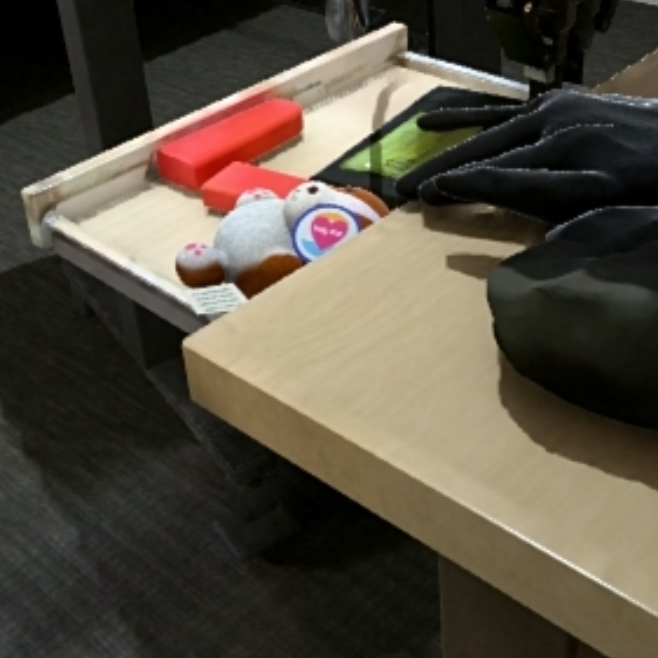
What's the distance to the spot at (574, 607) from the camera position? In mm, please. Number only.
=> 392
the spot at (57, 200) or the spot at (560, 624) nearer to camera
=> spot at (560, 624)
Which has more distance from the camera: the spot at (593, 321) or the spot at (225, 200)?
=> spot at (225, 200)
Verify: the spot at (656, 106) has smaller depth from the camera than the spot at (502, 572).
=> no
